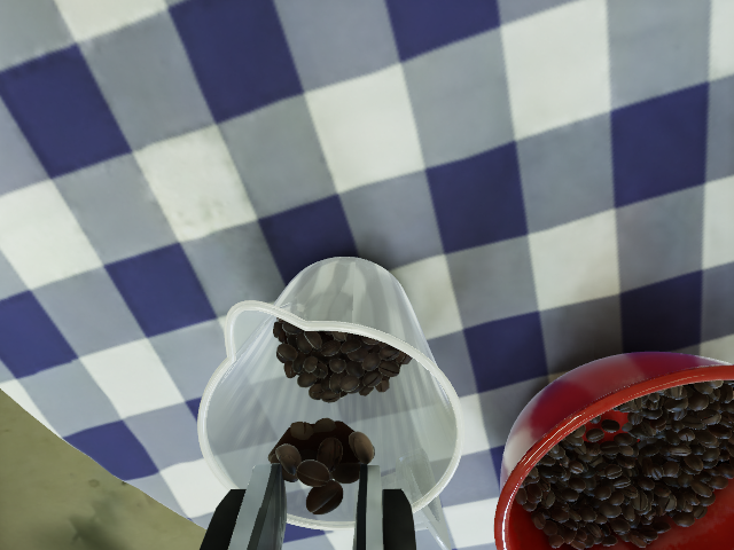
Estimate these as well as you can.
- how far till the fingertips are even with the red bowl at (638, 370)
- Approx. 60 mm
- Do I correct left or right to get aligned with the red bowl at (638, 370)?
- Right
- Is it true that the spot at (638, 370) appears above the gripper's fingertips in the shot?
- Yes
